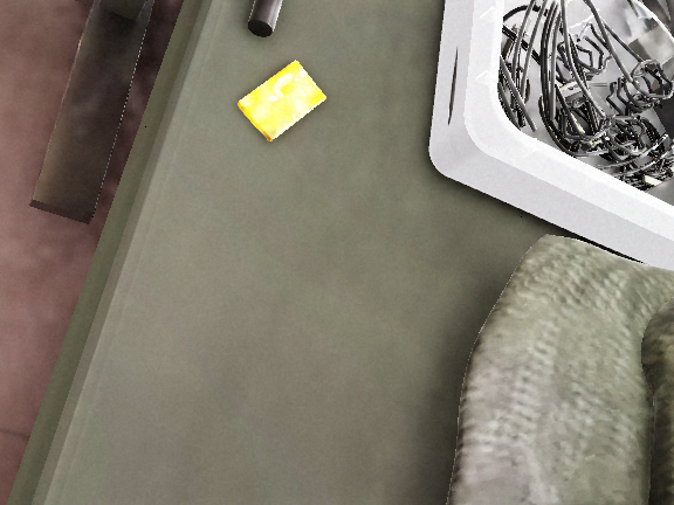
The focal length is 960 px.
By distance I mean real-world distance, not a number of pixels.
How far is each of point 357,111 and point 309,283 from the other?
18.8 cm

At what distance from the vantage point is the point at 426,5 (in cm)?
101.3

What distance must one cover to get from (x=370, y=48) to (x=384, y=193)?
0.508 ft

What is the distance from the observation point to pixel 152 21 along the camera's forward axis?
4.480 ft

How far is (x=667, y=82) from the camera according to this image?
1.05 m

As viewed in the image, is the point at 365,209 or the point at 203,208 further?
the point at 365,209

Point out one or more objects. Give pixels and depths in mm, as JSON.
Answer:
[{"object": "yellow block", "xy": [274, 98], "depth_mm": 884}, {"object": "black rod", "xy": [266, 15], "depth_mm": 887}]

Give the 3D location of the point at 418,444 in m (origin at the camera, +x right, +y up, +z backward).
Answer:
(0.072, -0.170, -0.850)

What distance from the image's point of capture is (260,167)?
2.831ft

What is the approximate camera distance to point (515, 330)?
814 mm

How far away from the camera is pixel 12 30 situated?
1270 millimetres

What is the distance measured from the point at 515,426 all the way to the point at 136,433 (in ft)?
0.98

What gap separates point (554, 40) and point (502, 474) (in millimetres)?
446

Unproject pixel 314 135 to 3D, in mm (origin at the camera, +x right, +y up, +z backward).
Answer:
(-21, 110, -899)

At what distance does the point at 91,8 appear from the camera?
1.22 m

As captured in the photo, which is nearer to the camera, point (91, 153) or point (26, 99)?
point (91, 153)

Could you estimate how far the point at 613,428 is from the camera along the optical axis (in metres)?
0.78

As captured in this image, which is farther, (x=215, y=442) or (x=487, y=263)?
(x=487, y=263)
